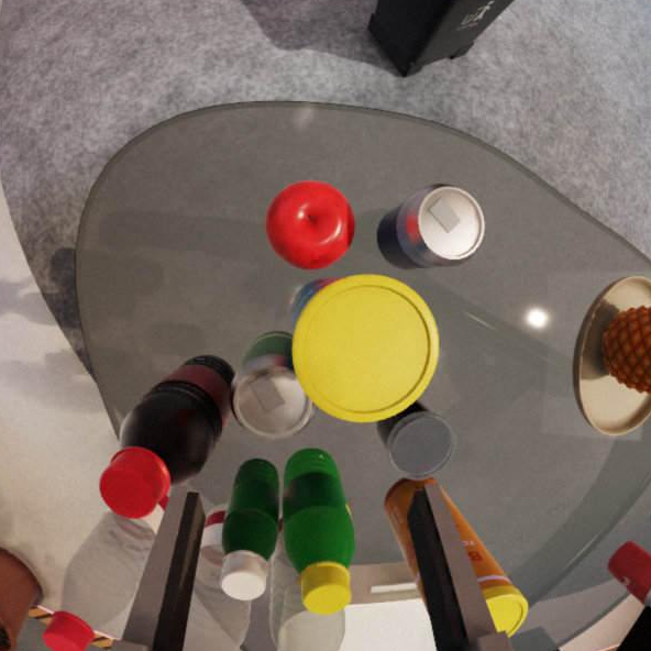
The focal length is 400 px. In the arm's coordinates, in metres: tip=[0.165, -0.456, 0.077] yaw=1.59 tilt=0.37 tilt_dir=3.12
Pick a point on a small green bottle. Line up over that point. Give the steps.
Small green bottle: pixel (260, 490)
Where the gripper would land: (295, 378)
Error right in the image: about -0.029 m
Error up in the image: about -0.115 m
Image right, in the arm's axes = (cos(yaw), sin(yaw)) = (cos(1.59), sin(1.59)) = (-0.019, 1.000)
Image up, in the arm's axes = (-sin(yaw), cos(yaw)) = (-1.000, -0.019)
Move = error right * image right + error up * image up = -0.029 * (-0.019, 1.000) + (-0.115) * (-1.000, -0.019) = (0.116, -0.027) m
Goal = tip + move = (0.165, -0.456) + (0.116, -0.027) = (0.281, -0.483) m
Length of the move = sqrt(0.116^2 + (-0.027)^2) = 0.119 m
Lined up before the move (within 0.02 m)? 0.119 >= 0.02, so no
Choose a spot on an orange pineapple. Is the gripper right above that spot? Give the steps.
Orange pineapple: pixel (638, 362)
Where the gripper would land: (295, 378)
Error right in the image: about 0.349 m
Error up in the image: about -0.019 m (measured parallel to the ground, though from here the point appears above the landing spot)
Image right, in the arm's axes = (cos(yaw), sin(yaw)) = (cos(1.59), sin(1.59)) = (-0.019, 1.000)
Image up, in the arm's axes = (-sin(yaw), cos(yaw)) = (-1.000, -0.019)
Move = error right * image right + error up * image up = 0.349 * (-0.019, 1.000) + (-0.019) * (-1.000, -0.019) = (0.012, 0.349) m
Goal = tip + move = (0.165, -0.456) + (0.012, 0.349) = (0.177, -0.107) m
Length of the move = sqrt(0.012^2 + 0.349^2) = 0.349 m
Lined up (within 0.02 m)? 0.349 >= 0.02, so no
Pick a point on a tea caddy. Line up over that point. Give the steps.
Tea caddy: pixel (381, 339)
Where the gripper would land: (295, 378)
Error right in the image: about 0.037 m
Error up in the image: about 0.033 m
Image right, in the arm's axes = (cos(yaw), sin(yaw)) = (cos(1.59), sin(1.59)) = (-0.019, 1.000)
Image up, in the arm's axes = (-sin(yaw), cos(yaw)) = (-1.000, -0.019)
Move = error right * image right + error up * image up = 0.037 * (-0.019, 1.000) + 0.033 * (-1.000, -0.019) = (-0.034, 0.036) m
Goal = tip + move = (0.165, -0.456) + (-0.034, 0.036) = (0.131, -0.420) m
Length of the move = sqrt((-0.034)^2 + 0.036^2) = 0.050 m
Lined up before the move (within 0.02 m)? 0.050 >= 0.02, so no
